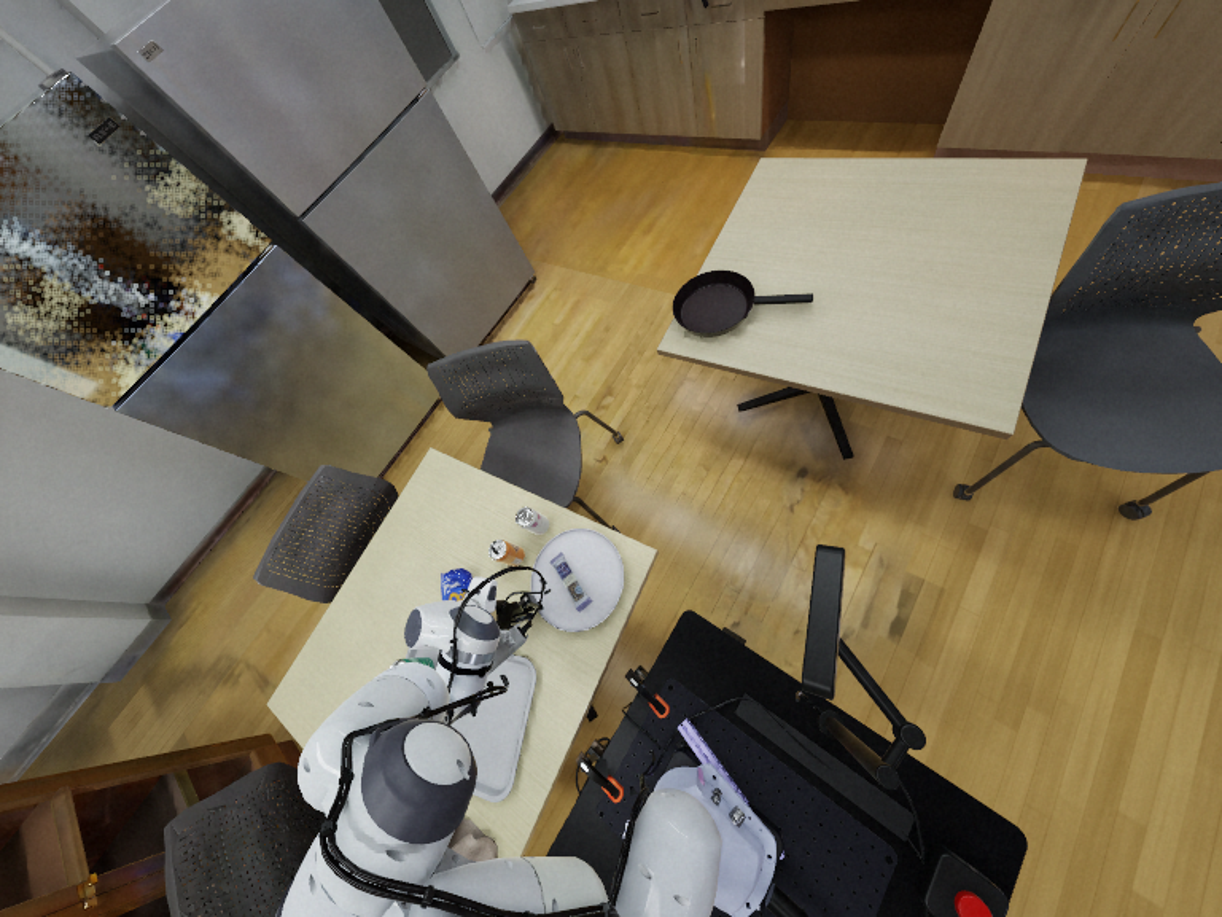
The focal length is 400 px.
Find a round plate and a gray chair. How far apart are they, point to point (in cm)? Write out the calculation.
Round plate: pixel (600, 570), depth ≈ 105.3 cm
Gray chair: pixel (527, 425), depth ≈ 171.8 cm
Difference in the image plane ≈ 55.1 cm
Depth difference = 171.8 − 105.3 = 66.5 cm
Total distance = √(difference in the image plane² + depth difference²) = √(55.1² + 66.5²) = 86.4 cm
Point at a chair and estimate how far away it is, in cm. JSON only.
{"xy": [1163, 386], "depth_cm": 110.3}
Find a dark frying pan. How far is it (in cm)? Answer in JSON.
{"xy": [700, 306], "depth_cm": 130.5}
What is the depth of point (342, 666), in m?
1.178
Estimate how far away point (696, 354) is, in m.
1.241
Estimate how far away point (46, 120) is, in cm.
109.4
